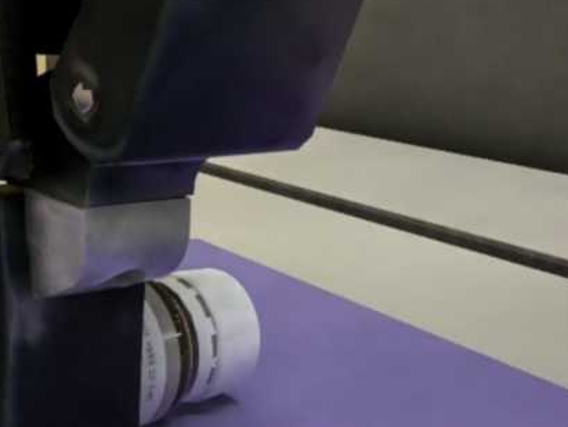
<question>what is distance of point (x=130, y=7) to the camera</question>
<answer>~9.6 cm</answer>
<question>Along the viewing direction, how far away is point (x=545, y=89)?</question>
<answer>~54.6 cm</answer>
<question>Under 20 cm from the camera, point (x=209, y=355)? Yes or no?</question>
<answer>yes</answer>
